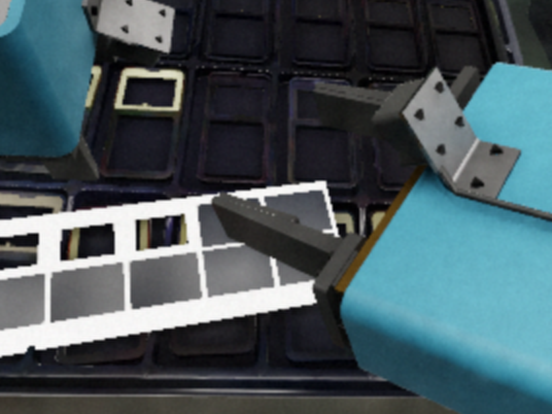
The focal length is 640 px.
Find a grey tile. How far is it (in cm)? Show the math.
Location: (76, 304)
Edges: (84, 268), (90, 316)
Span in the image = √((90 - 84)² + (316 - 268)²) = 48 px
Actual span ≈ 3.0 cm
Depth = focal length × actual span / span in the image = 640 × 3.0 / 48 = 40.0 cm
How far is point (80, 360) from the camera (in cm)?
35.5
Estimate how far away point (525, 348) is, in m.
0.18
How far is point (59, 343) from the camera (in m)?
0.36
